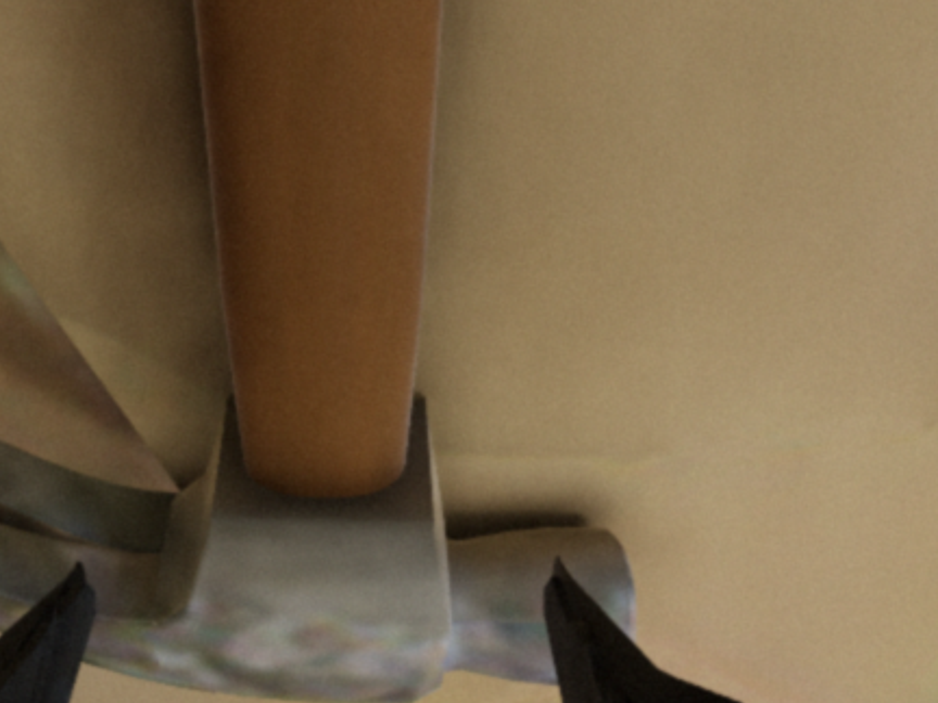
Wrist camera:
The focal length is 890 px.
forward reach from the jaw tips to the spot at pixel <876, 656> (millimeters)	56
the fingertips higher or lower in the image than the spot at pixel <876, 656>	higher
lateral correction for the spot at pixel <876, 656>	right
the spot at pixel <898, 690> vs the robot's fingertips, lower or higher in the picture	lower
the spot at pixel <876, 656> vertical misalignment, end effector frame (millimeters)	64 down
